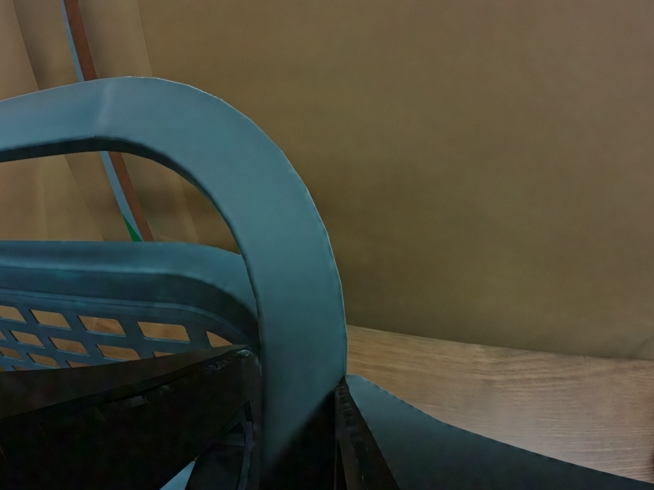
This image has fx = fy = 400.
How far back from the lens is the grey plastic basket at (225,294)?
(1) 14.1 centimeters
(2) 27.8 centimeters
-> (1)
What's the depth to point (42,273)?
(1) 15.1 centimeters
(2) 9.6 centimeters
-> (1)
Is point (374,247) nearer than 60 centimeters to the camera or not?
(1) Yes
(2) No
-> (1)
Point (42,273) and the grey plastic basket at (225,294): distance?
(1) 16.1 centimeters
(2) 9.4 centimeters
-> (2)
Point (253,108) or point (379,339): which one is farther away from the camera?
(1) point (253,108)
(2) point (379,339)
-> (2)
